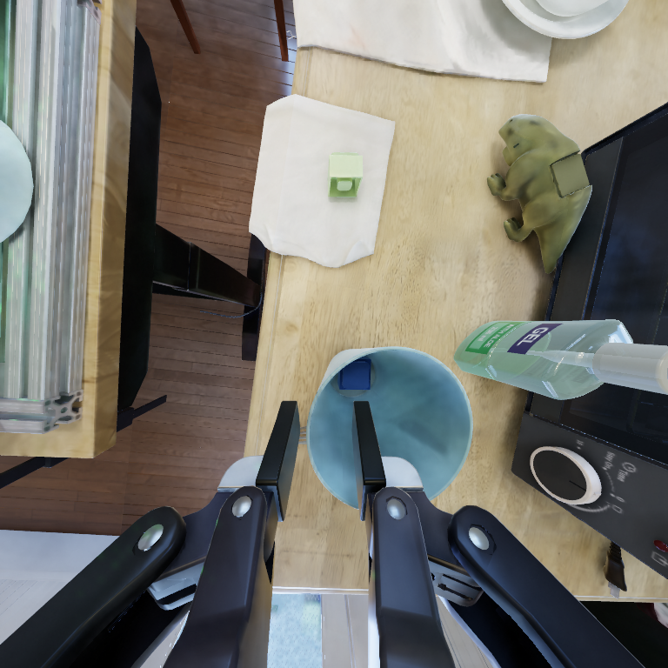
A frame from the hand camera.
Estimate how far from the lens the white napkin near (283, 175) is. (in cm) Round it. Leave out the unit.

21

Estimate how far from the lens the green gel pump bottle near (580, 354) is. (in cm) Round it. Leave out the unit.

14

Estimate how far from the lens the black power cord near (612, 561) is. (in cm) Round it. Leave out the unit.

26

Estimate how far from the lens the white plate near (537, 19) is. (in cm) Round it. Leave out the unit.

21

